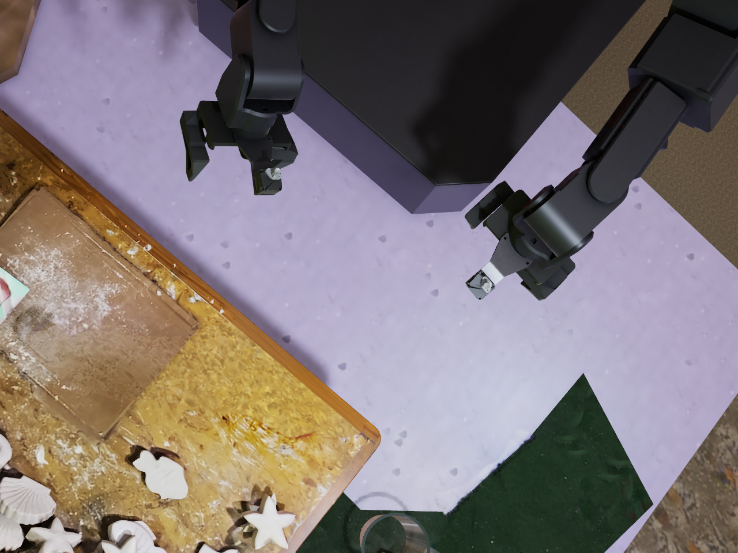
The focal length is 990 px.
i need the depth for the white fish cast near column 164, row 480 -> around 4.2 ft
How far back from the lens is the clear cup near column 421, row 543? -> around 5.2 ft
Tell me if the point at column 665, row 139 is farther away than the brown mat near column 116, row 341. Write 1 for yes and 0 for no. -> 0
How far from the camera would you say the green square slab near column 17, row 286 is? -> around 4.2 ft
In this image, which is closer: the point at column 123, row 294 or the point at column 5, row 72? -> the point at column 123, row 294
What is the distance between the camera and the starfish near column 44, row 540? -> around 4.0 ft
